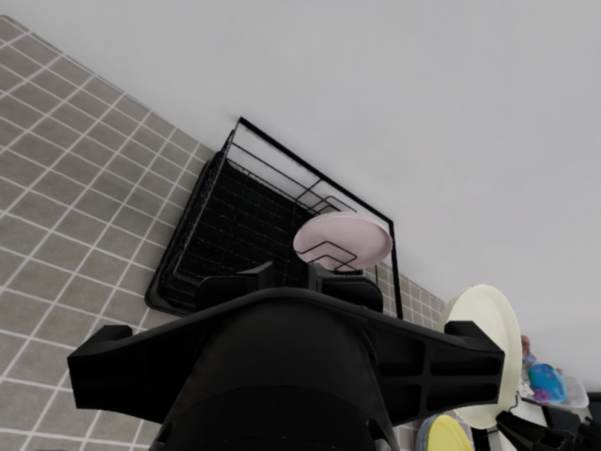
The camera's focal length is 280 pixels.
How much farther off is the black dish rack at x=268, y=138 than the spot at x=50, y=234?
14.6 centimetres
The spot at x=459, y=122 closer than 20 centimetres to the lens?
no
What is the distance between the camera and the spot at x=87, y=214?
38.0 centimetres
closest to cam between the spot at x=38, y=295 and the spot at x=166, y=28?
the spot at x=38, y=295
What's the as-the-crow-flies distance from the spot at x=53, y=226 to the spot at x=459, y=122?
59.5 centimetres
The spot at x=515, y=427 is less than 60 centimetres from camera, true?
yes
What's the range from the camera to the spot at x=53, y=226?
35.1 centimetres
